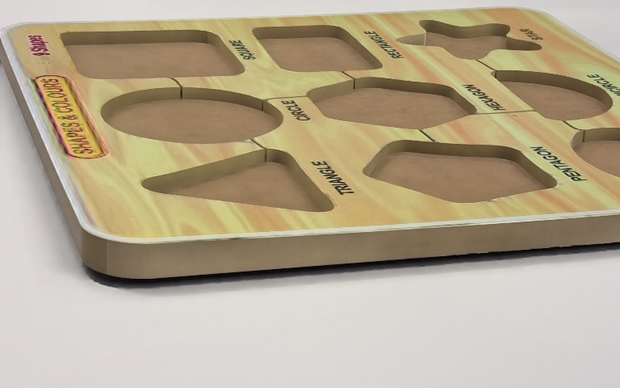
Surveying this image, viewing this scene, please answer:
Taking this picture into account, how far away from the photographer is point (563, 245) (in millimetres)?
359

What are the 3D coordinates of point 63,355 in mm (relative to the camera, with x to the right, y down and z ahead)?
(-48, 31, 303)

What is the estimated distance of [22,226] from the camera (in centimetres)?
36.3

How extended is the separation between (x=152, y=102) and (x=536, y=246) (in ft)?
0.43

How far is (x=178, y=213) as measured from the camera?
0.35 meters

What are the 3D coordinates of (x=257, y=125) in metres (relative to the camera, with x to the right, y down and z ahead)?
(-0.014, -0.018, 0.423)

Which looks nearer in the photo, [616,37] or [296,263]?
[296,263]

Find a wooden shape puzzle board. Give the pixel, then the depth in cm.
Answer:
(483, 107), 43.7 cm

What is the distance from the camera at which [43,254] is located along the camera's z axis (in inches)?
13.71

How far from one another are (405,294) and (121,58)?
0.17 metres

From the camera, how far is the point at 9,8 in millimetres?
544

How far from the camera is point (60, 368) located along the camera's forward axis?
298 mm

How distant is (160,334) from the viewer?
313mm

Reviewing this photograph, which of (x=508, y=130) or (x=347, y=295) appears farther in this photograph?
(x=508, y=130)

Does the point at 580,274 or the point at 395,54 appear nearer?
the point at 580,274

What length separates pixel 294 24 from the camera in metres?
0.51

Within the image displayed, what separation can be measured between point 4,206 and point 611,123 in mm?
165

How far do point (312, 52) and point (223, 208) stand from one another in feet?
0.49
